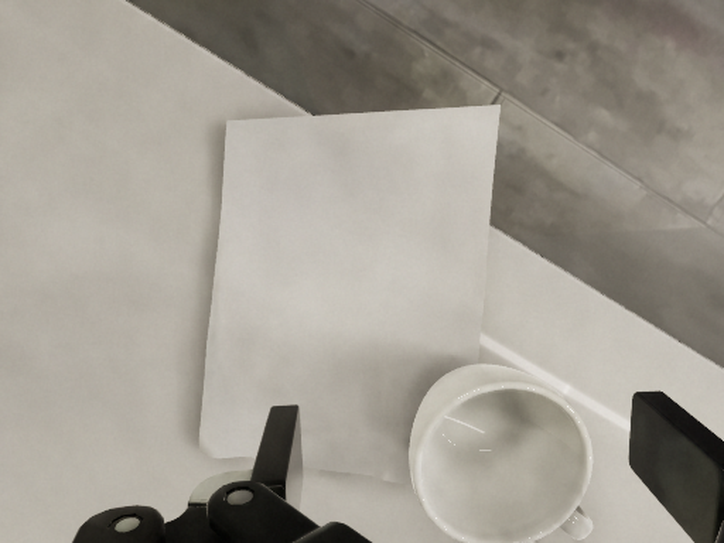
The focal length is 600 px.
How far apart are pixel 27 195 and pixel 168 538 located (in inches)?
6.78

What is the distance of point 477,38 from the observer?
3.411ft

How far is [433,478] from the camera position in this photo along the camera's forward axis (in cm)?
23.2

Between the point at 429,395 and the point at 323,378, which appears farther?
the point at 323,378

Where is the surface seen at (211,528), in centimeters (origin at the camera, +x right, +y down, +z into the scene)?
(-2.7, 4.5, 10.6)

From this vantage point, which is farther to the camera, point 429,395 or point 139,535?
point 429,395

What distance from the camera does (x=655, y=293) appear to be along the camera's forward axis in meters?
1.147

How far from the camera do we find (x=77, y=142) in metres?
0.226

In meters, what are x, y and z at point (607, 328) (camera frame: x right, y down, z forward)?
(0.103, 0.024, 0.252)

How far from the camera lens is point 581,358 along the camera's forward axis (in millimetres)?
254

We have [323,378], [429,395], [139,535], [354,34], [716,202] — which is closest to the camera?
[139,535]

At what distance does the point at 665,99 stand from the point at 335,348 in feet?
3.460

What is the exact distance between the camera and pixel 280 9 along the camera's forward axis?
1.014 metres

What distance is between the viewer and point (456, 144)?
0.231 metres

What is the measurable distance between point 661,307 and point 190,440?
110.9cm

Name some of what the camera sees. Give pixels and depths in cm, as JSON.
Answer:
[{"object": "small white mug", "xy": [522, 487], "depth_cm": 23.5}]

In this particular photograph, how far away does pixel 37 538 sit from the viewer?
25.7cm

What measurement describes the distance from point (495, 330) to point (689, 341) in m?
1.095
